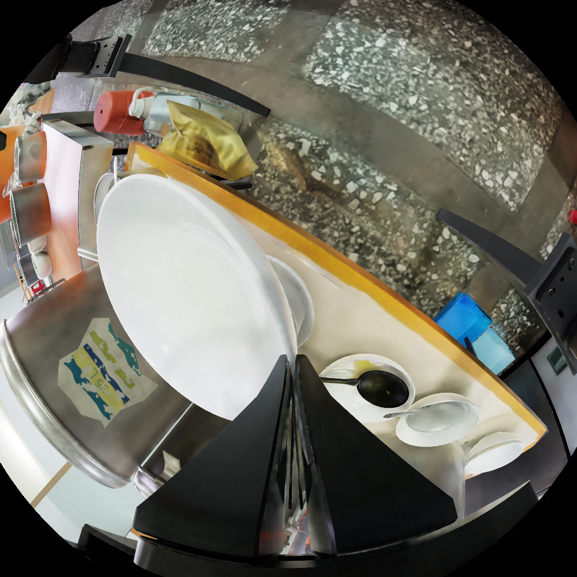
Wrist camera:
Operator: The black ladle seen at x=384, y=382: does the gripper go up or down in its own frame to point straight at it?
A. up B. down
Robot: B
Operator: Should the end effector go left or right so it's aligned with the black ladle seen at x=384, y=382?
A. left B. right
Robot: B
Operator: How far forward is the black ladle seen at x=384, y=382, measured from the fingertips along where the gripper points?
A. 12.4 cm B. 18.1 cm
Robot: B
